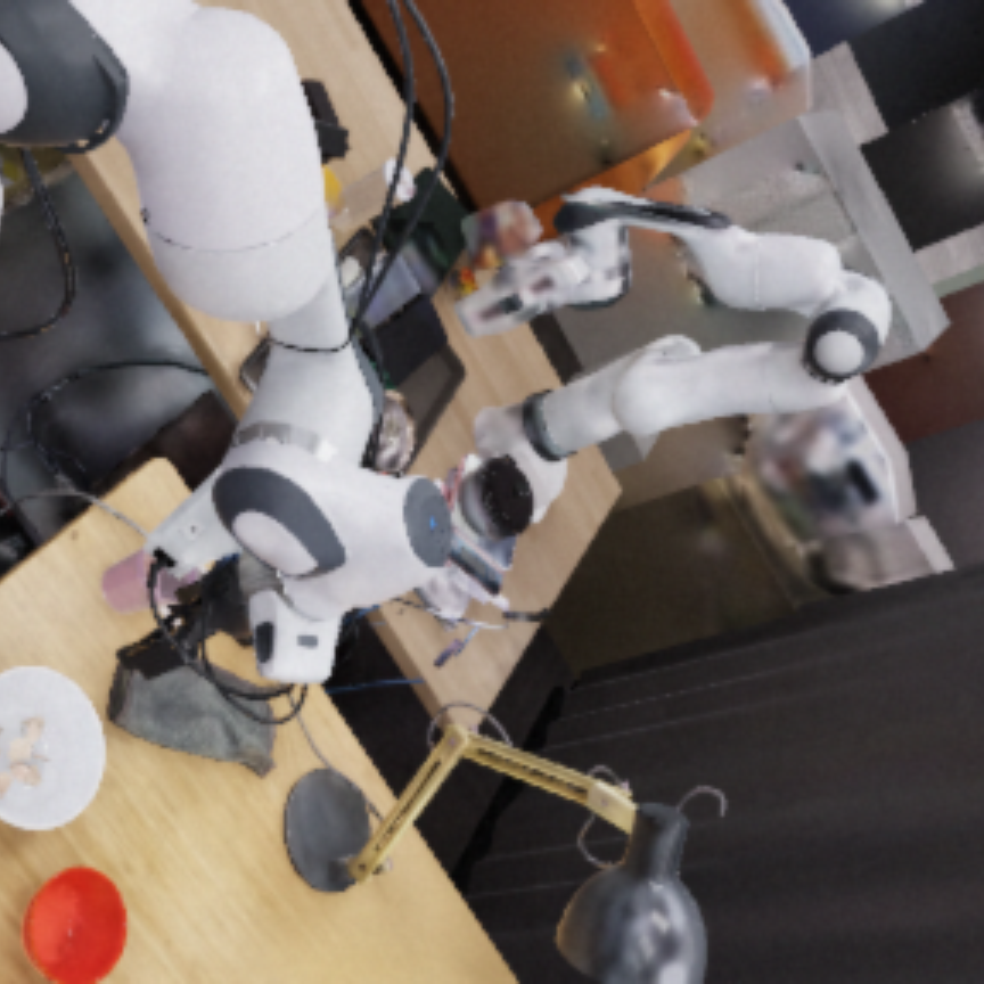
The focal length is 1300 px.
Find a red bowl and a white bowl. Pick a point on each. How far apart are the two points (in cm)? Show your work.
Red bowl: pixel (59, 924), depth ≈ 127.4 cm
White bowl: pixel (46, 688), depth ≈ 130.4 cm
Gap in the image plane ≈ 22.7 cm
Depth gap = 130.4 - 127.4 = 3.0 cm
Straight-line distance = √(gap in the image plane² + depth gap²) = √(22.7² + 3.0²) = 22.9 cm
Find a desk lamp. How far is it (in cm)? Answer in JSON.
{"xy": [644, 893], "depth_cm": 126.9}
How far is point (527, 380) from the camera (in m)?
2.470
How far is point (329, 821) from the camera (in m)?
1.594
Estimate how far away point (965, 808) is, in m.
2.315
